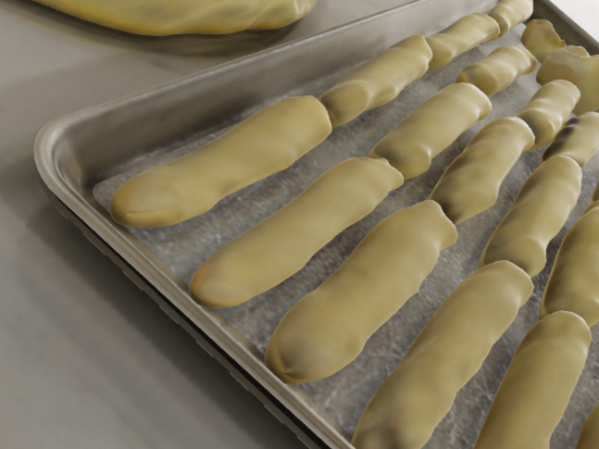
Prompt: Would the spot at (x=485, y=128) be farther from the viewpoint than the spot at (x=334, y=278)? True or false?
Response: True.

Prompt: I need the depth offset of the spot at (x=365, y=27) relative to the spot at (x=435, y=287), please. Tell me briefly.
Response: Approximately 12.0cm.

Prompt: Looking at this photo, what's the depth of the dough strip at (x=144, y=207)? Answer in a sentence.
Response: It's roughly 27.8cm from the lens.

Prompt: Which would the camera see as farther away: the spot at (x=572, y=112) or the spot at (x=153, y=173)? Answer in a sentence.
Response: My answer is the spot at (x=572, y=112).

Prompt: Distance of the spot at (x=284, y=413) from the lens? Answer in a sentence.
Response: That's 26.1cm.

